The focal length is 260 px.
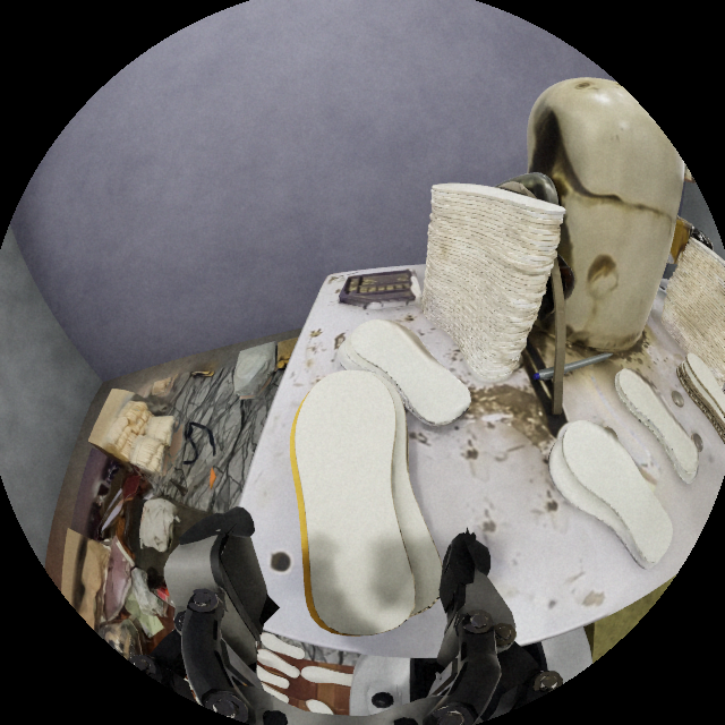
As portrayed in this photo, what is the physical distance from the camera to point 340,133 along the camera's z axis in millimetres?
906

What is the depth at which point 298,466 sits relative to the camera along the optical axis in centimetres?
16.3

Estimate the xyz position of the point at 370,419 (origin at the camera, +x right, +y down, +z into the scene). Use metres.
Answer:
(0.006, 0.040, 0.181)

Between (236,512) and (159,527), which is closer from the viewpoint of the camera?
(236,512)

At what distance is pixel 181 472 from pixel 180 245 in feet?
4.278

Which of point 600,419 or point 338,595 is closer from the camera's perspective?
point 338,595

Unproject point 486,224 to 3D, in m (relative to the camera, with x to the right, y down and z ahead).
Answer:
(0.121, -0.135, 0.211)

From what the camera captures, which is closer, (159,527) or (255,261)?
(159,527)

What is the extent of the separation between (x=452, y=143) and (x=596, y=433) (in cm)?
142.7

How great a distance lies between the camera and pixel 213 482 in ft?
3.401

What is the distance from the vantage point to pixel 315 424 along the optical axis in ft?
0.612

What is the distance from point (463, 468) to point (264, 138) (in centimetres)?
147.1

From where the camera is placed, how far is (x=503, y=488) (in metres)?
0.178

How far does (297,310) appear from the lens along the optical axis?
1.601 m

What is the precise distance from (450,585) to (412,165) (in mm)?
1462

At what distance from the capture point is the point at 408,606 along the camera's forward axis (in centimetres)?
9.0

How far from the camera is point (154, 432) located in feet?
3.607
